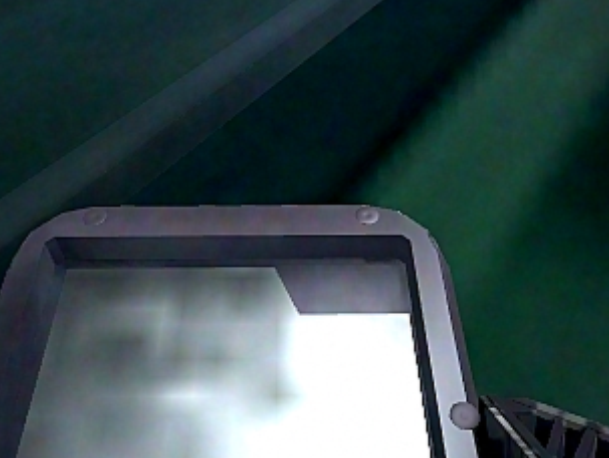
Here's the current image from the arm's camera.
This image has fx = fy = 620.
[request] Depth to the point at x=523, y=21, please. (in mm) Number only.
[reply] 467
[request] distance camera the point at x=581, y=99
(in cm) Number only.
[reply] 36.0
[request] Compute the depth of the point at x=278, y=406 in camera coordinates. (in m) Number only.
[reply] 0.064
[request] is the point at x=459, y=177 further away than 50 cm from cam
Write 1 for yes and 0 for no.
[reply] 0
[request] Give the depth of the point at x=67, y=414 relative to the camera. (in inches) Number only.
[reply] 2.5
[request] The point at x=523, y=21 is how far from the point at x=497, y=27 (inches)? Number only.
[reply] 0.8
